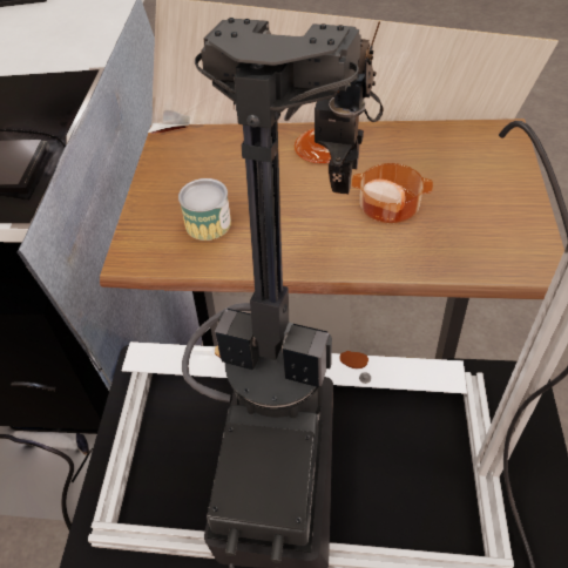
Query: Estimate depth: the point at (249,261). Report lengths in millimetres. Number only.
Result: 830
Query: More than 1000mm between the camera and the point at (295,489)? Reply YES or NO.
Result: NO
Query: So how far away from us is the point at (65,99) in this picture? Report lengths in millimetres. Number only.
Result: 1084
